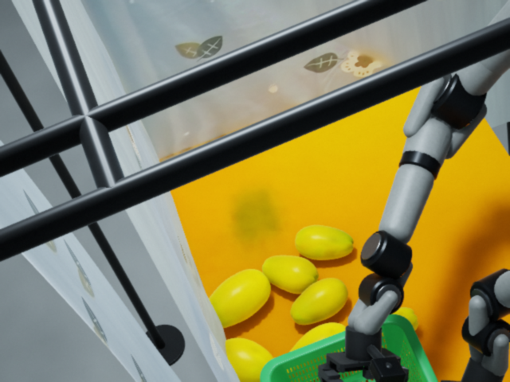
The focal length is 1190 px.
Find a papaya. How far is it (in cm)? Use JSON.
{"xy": [311, 245], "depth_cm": 212.7}
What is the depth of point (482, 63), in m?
1.837
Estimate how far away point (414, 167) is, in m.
1.863
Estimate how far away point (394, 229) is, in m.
1.829
